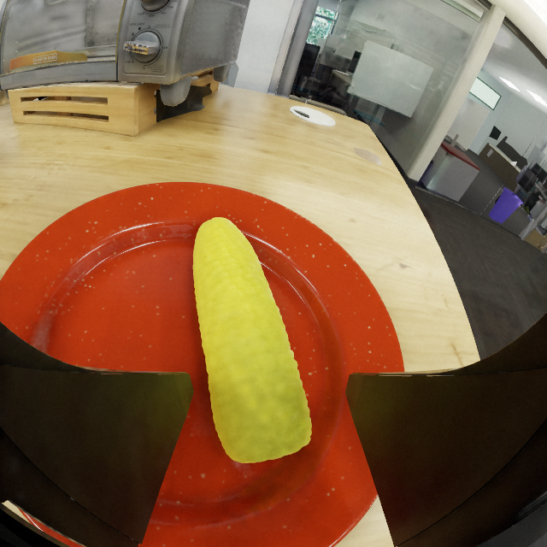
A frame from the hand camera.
Q1. What's the distance to point (220,456) from the camera position, in cm? Number only.
A1. 11.2

Q2. Estimate how far point (136,184) lies from point (64,267) in the physical scene. I need it in cm. Number only.
A2. 11.5

Q3. I'm trying to tell which is farther from the camera, point (178,518) or point (236,492).
A3. point (236,492)

Q4. Tell me how far it is between point (236,492) and point (178,518). I need it in cm. Number only.
A4. 3.2

